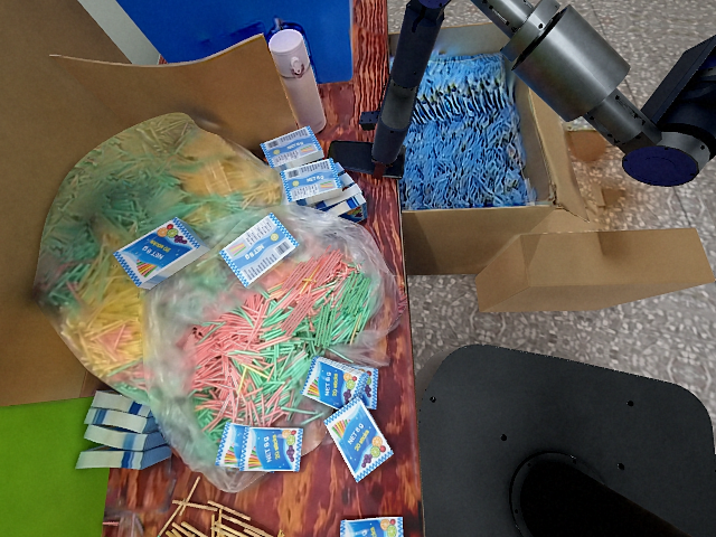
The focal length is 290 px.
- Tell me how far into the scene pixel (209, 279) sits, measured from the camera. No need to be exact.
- 46 cm
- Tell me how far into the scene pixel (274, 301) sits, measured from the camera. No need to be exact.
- 50 cm
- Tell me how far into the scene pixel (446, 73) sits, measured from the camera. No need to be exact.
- 91 cm
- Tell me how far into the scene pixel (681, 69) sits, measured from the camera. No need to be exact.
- 35 cm
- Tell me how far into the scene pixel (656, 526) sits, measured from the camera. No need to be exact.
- 37 cm
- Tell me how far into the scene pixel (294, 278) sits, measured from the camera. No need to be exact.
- 50 cm
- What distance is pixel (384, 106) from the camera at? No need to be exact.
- 43 cm
